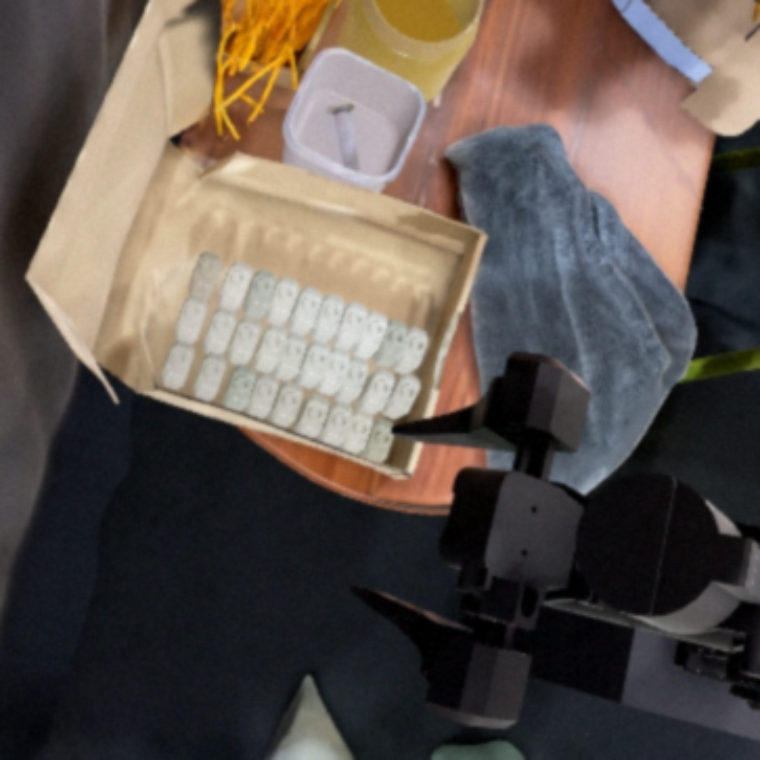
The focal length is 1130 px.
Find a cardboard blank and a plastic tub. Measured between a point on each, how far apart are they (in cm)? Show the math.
Cardboard blank: pixel (702, 45), depth ≈ 102.6 cm
Plastic tub: pixel (331, 78), depth ≈ 94.0 cm
Difference in the image plane ≈ 34.2 cm
Depth difference = 102.6 − 94.0 = 8.6 cm
Total distance = √(difference in the image plane² + depth difference²) = √(34.2² + 8.6²) = 35.3 cm
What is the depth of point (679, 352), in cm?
96.1
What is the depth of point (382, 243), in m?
0.94
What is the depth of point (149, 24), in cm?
70.8
